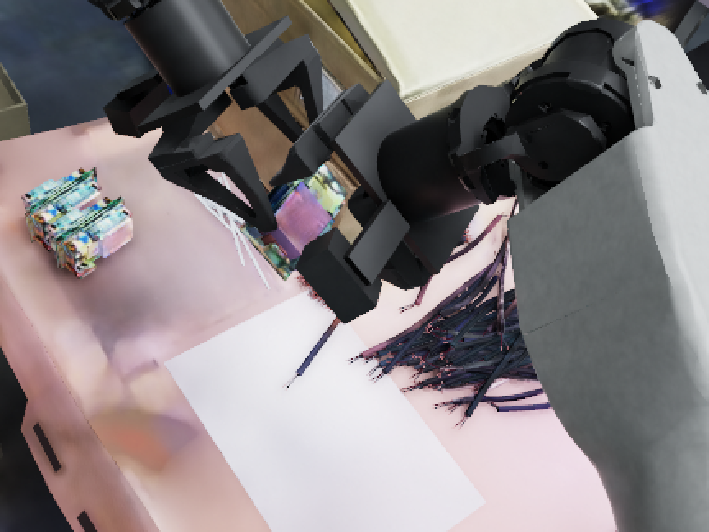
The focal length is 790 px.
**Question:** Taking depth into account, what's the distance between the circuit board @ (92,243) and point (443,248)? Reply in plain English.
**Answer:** Around 48.3 cm, point to point.

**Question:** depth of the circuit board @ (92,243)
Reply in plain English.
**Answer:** Roughly 83.2 cm from the viewpoint.

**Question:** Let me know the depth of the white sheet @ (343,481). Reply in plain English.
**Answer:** Roughly 77.4 cm.

